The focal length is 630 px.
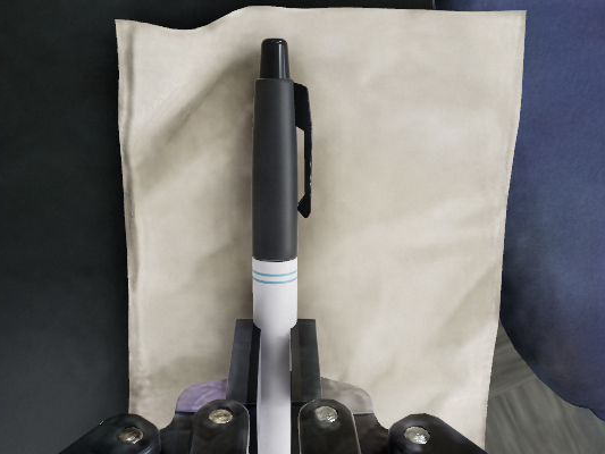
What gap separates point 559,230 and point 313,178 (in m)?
0.307

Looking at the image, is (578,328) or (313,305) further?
(578,328)

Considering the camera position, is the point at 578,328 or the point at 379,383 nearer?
the point at 379,383

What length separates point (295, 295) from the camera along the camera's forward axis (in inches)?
6.67

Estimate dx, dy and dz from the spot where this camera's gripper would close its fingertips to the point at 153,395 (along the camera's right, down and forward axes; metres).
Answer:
(-0.037, 0.016, 0.008)

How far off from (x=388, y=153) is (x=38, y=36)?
0.100m

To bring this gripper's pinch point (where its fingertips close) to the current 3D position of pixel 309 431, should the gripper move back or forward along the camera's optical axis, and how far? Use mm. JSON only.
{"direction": "back", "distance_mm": 51}

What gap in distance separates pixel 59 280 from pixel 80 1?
0.079 m

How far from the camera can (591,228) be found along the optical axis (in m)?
0.430

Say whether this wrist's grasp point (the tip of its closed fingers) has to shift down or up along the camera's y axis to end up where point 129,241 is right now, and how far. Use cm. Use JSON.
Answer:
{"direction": "up", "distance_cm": 3.0}

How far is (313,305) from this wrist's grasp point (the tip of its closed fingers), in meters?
0.016

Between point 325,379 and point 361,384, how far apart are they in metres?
0.035

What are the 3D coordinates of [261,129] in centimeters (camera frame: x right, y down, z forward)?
(-1.0, -2.4, 15.6)

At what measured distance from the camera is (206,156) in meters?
0.168

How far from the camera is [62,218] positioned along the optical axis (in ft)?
0.585

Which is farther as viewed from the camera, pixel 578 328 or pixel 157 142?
pixel 578 328

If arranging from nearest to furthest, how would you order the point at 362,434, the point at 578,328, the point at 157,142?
1. the point at 362,434
2. the point at 157,142
3. the point at 578,328

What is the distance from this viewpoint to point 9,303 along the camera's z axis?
0.184 meters

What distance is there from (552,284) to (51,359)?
35.3 cm

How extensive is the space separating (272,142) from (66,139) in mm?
61

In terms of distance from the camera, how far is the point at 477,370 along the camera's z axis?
0.618ft

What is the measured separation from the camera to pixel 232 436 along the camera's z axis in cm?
12.7

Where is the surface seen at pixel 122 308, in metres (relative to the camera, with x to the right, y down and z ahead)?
(-0.053, 0.024, 0.185)

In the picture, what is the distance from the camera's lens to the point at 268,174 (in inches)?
6.21

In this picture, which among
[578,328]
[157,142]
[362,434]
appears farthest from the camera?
[578,328]

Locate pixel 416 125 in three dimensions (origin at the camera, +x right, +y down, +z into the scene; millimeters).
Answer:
(30, -27, 170)

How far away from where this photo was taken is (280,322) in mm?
167
